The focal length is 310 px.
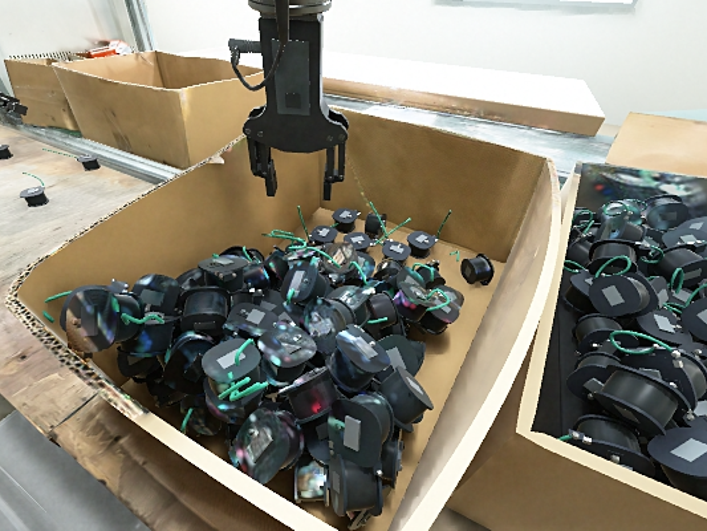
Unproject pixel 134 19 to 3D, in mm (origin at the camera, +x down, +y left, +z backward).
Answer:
(-791, 709, -938)

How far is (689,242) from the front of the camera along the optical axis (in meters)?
0.306

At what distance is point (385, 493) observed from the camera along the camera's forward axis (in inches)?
8.59

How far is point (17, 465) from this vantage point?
59.7 centimetres

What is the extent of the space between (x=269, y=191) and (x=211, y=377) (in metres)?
0.200

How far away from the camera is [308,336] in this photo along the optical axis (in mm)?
213

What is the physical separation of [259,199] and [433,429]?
0.300m

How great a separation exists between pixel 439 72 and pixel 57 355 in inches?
62.36

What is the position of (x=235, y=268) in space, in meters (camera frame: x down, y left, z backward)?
(0.003, 0.090, -0.226)

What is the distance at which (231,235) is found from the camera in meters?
0.342

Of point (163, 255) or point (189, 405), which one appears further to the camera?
point (163, 255)

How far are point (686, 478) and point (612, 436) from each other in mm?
31

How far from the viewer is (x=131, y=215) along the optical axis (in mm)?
234

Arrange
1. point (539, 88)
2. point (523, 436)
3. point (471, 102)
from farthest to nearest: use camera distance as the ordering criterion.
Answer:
point (539, 88), point (471, 102), point (523, 436)

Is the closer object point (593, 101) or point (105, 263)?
point (105, 263)

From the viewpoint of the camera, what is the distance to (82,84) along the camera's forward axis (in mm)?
593

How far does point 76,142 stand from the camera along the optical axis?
0.680m
